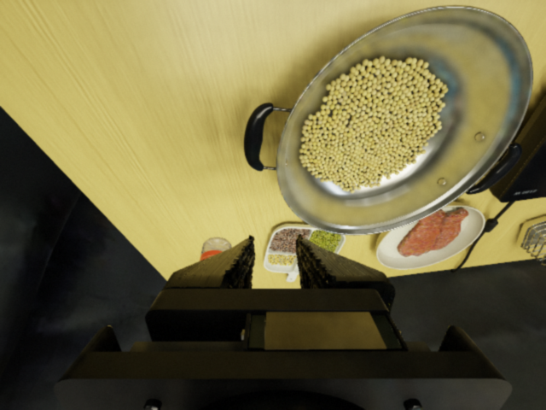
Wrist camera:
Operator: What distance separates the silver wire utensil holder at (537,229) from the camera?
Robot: 0.495 meters
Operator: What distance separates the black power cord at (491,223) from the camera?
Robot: 0.444 meters
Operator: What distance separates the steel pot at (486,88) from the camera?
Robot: 0.245 meters
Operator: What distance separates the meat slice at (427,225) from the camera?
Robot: 0.446 meters
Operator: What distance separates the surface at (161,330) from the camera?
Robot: 0.065 meters
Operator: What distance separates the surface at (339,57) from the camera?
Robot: 0.191 meters
